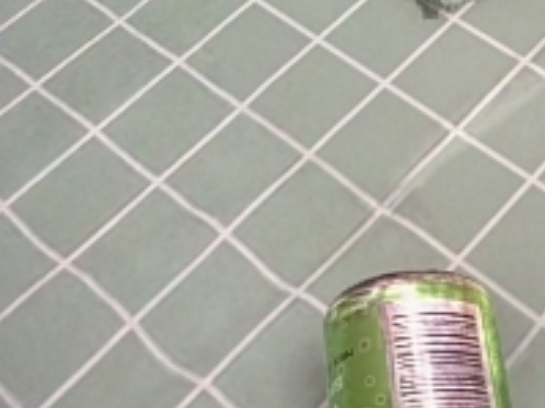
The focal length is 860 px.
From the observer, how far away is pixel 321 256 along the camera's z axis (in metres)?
0.33

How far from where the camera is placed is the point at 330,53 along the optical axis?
1.238 feet

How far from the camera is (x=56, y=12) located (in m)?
0.41

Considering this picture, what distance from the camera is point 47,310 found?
0.33 metres

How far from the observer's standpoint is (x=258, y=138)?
35.7 cm

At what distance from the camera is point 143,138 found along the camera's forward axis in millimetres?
364

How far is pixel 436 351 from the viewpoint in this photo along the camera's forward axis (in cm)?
24.0

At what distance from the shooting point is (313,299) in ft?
1.03
